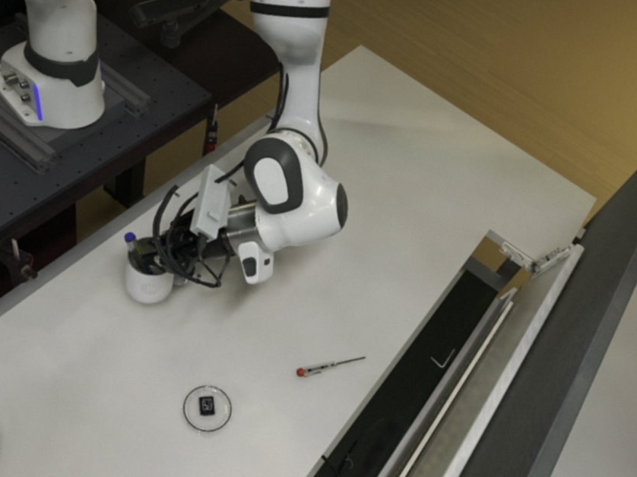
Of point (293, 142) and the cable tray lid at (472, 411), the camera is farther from the cable tray lid at (472, 411).
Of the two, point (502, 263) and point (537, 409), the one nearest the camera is point (537, 409).
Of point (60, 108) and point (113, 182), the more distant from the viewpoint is point (113, 182).
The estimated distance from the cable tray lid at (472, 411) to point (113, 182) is 57.8 in.
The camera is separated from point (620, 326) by 57.2 in.
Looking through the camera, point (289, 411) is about 44.1 in away.
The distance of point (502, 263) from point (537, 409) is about 43.3 in.
